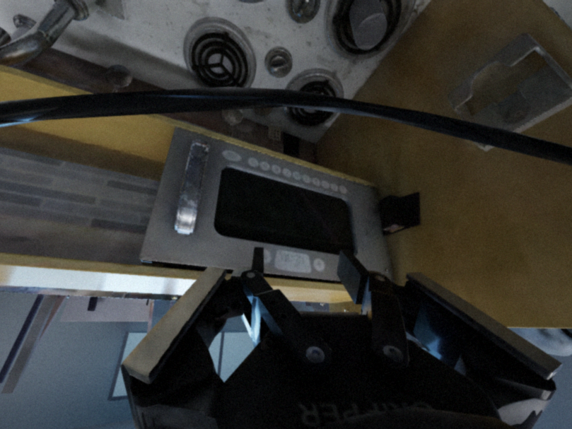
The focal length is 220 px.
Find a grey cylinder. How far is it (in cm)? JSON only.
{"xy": [370, 13], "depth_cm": 29.1}
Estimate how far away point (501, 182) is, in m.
0.218
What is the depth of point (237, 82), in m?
0.435
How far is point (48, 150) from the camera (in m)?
0.297
